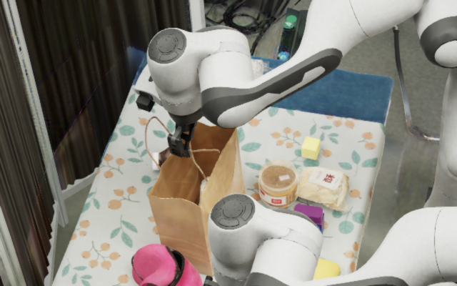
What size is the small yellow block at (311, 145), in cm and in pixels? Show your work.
True span ≈ 4.5 cm
Edge pixels: (308, 157), (313, 138)
Apparent span = √((313 - 308)² + (157 - 138)²) = 20 px
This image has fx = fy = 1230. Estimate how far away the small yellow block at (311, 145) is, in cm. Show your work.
Distance = focal length × true span / apparent span = 1230 × 4.5 / 20 = 276.8 cm
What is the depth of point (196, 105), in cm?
221.8
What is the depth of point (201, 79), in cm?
212.0
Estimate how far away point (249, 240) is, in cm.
188.9
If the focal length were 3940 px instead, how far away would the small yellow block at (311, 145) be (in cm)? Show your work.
Distance = focal length × true span / apparent span = 3940 × 4.5 / 20 = 886.5 cm
